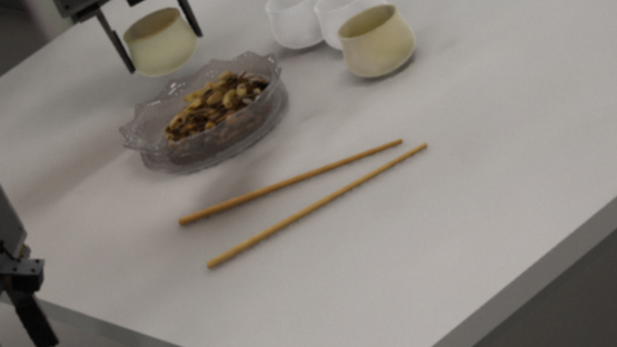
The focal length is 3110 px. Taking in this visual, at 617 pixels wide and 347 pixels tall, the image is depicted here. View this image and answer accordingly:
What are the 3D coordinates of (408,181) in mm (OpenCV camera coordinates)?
(95, 8, 2962)

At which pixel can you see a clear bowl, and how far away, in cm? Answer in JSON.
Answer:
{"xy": [188, 158], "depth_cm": 320.6}

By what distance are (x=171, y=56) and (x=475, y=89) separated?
17.50 inches

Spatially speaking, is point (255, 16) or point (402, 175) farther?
point (255, 16)

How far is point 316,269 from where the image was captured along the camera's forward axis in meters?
2.88

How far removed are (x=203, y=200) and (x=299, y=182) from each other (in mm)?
119

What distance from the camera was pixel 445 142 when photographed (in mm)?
3003

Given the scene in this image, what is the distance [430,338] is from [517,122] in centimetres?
37.5

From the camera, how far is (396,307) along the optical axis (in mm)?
2741

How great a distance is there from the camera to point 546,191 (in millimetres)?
2810

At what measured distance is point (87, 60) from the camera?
12.022 feet

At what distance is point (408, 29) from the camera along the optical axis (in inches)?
126.38

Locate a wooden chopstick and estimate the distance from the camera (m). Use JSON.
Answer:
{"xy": [245, 197], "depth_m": 3.086}

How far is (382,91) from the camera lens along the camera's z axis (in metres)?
3.18

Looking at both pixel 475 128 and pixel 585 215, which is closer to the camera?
pixel 585 215

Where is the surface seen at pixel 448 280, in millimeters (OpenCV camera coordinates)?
(124, 95, 2741)

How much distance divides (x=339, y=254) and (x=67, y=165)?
59.2cm

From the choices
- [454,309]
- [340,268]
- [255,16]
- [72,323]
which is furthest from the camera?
[255,16]

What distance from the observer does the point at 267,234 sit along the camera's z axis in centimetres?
298.9
